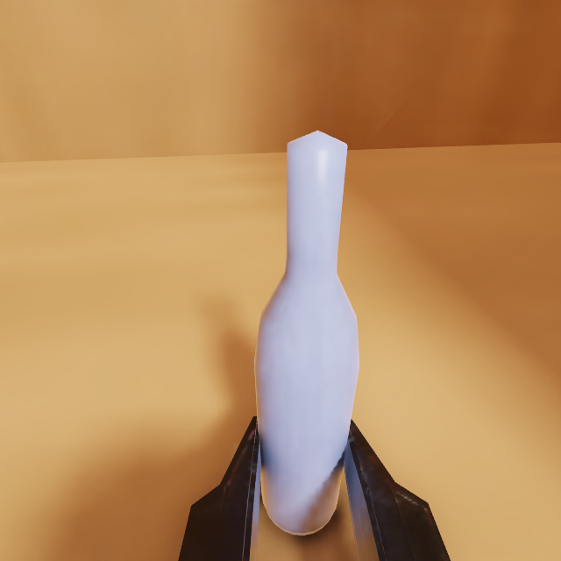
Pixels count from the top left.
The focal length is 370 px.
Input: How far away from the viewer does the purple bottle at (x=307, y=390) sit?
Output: approx. 2.9 inches
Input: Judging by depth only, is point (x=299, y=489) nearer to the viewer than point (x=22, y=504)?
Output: yes
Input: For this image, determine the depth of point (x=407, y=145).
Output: approx. 17.7 inches
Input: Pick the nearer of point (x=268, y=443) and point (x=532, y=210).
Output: point (x=268, y=443)
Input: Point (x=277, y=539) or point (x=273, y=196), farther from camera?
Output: point (x=273, y=196)
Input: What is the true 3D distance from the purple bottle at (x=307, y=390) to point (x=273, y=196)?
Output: approx. 10.4 inches
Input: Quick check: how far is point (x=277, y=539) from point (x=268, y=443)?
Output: approx. 1.6 inches
